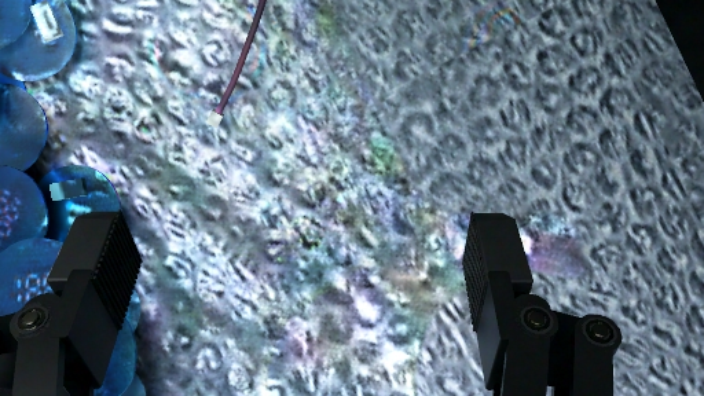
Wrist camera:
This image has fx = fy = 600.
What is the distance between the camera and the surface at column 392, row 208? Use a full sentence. The distance between the lens and the surface at column 392, row 208 is 21.5cm.
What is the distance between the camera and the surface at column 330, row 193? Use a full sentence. The distance between the lens and the surface at column 330, row 193 is 21.5cm.
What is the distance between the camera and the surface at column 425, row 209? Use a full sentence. The distance between the lens and the surface at column 425, row 209 is 21.5cm.
